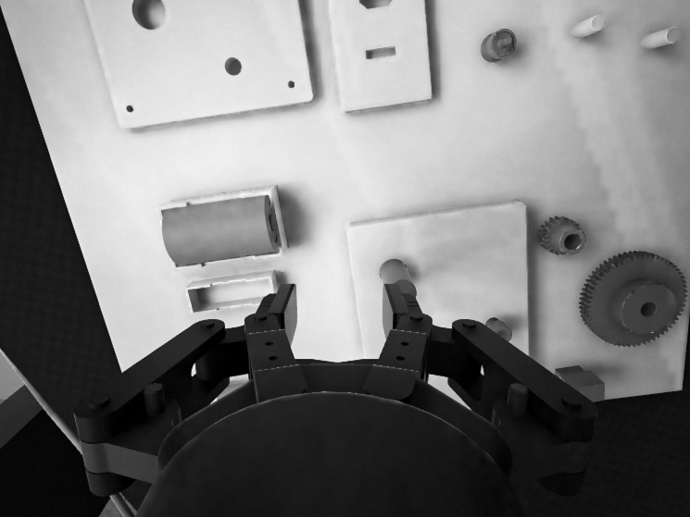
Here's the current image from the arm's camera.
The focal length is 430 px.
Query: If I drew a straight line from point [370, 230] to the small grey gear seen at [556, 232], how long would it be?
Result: about 11 centimeters
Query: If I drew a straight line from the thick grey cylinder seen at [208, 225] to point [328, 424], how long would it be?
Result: about 19 centimeters
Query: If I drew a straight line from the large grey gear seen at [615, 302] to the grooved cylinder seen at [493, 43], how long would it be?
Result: about 17 centimeters
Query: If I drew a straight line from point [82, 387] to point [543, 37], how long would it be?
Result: about 37 centimeters
